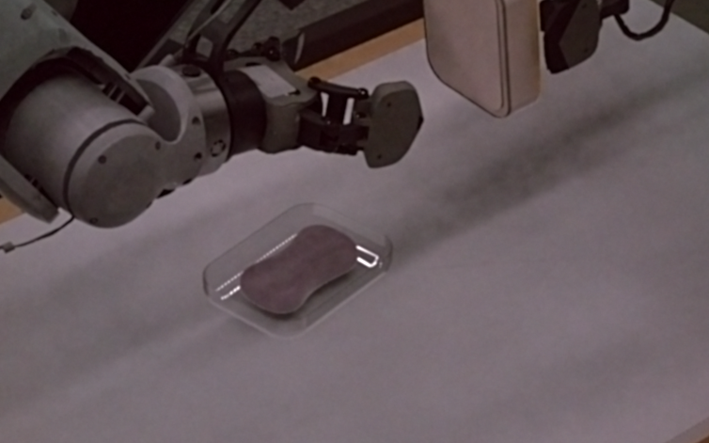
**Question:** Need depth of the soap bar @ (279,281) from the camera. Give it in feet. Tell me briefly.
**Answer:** Seen from the camera, the soap bar @ (279,281) lies at a depth of 6.1 feet.

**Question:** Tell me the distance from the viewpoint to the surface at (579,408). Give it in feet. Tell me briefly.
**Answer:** The surface at (579,408) has a depth from the camera of 5.9 feet.

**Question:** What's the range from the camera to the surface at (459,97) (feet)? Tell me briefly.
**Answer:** The range from the camera to the surface at (459,97) is 6.9 feet.

